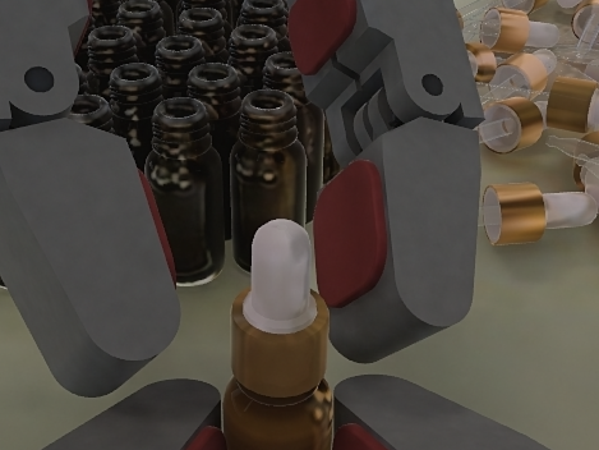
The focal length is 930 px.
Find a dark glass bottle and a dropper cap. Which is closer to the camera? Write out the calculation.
Dark glass bottle: pixel (261, 201), depth ≈ 28.0 cm
Dropper cap: pixel (300, 347), depth ≈ 17.8 cm
Compare the depths: 17.8 < 28.0
Closer: dropper cap
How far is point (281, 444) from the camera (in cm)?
18.9
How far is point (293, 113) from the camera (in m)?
0.273
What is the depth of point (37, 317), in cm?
18.9
